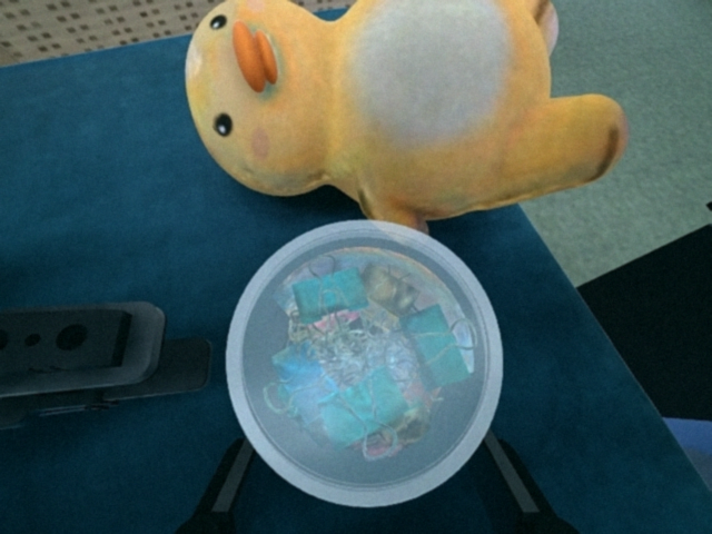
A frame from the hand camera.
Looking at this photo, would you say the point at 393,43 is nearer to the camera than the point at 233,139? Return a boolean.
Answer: True
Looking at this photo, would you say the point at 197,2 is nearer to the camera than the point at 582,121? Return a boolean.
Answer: False
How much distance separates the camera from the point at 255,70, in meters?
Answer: It's 0.115 m away.
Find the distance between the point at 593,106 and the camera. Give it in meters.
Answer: I'd estimate 0.108 m.
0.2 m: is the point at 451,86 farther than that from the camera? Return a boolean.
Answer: False
